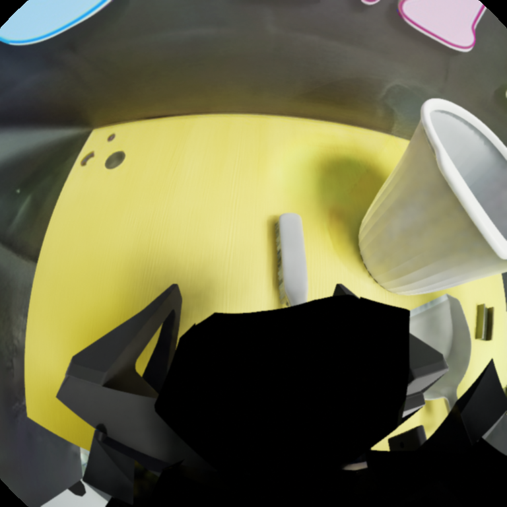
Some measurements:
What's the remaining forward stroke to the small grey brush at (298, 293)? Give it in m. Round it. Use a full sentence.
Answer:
Along the tool axis, the small grey brush at (298, 293) sits beyond the tool tip by 0.12 meters.
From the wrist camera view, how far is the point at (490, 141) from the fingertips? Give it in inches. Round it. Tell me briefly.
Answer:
The point at (490, 141) lies roughly 16 inches from the fingertips.
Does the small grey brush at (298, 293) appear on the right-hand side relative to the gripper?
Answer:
Yep.
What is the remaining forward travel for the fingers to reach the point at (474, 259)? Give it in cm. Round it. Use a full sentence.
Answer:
In the pointing direction, the distance still to close between the jaws and the point at (474, 259) is 3 centimeters.
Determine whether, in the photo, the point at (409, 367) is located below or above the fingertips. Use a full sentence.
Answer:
The point at (409, 367) appears below the fingertips in the photo.
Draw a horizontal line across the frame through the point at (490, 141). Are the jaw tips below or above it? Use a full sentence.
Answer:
In the frame, the jaw tips are below the point at (490, 141).
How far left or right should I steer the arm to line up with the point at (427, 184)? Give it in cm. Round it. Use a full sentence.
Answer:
With respect to the gripper tips, the lateral displacement of the point at (427, 184) is 17 centimeters to the right.
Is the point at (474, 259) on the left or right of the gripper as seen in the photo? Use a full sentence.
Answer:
In this image, the point at (474, 259) sits on the gripper's right.
